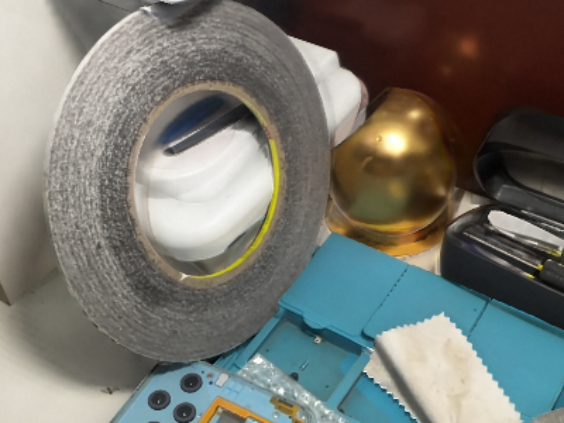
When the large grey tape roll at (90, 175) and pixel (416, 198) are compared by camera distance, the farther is pixel (416, 198).
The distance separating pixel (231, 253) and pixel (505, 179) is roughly 145 mm.
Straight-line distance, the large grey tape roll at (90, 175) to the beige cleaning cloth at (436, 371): 159 mm.
